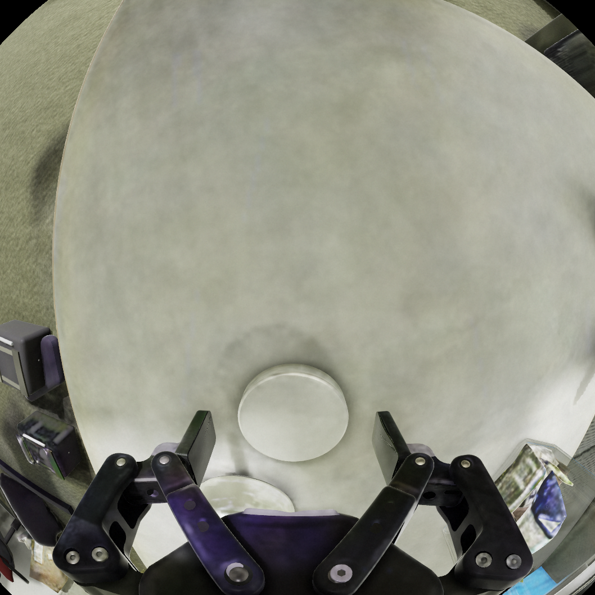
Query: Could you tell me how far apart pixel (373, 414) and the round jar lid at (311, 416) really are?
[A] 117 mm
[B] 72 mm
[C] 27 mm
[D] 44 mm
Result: D
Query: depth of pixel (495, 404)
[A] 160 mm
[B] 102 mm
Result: A
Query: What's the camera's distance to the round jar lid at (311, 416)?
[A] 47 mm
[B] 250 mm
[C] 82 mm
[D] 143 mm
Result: D
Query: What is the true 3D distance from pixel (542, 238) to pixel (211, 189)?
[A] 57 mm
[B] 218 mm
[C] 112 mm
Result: B
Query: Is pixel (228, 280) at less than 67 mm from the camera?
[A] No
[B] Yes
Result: A
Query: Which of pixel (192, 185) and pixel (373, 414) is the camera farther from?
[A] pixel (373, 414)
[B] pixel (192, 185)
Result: A
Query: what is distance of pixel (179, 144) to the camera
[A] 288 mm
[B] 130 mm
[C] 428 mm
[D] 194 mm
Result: B
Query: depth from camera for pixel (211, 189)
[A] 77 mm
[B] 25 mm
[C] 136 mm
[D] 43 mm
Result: C
